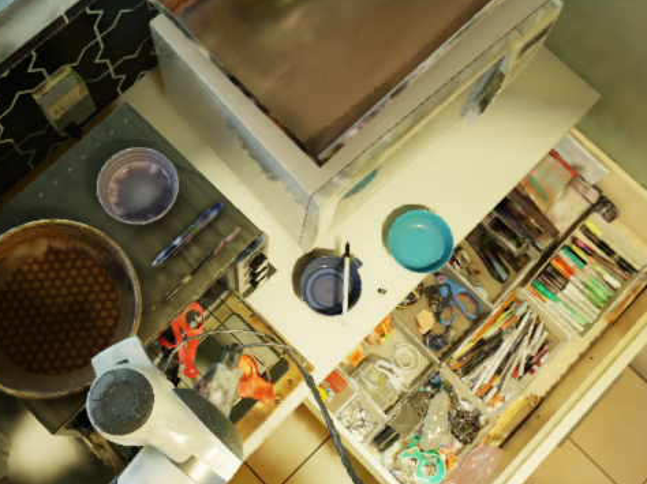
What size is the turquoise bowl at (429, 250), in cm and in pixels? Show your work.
Actual size: about 11.9 cm
Opposite edges: (397, 218), (444, 265)
Size in pixels = sqrt((444 - 397)^2 + (265 - 218)^2) = 66 px
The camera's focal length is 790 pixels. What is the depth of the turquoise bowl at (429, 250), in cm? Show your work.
Distance = focal length * actual size / size in pixels = 790 * 11.9 / 66 = 142.4 cm
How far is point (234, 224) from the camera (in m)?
1.176
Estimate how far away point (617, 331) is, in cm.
154.6
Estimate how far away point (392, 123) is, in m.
1.172
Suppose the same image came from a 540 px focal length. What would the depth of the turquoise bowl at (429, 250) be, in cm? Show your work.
Distance = focal length * actual size / size in pixels = 540 * 11.9 / 66 = 97.4 cm
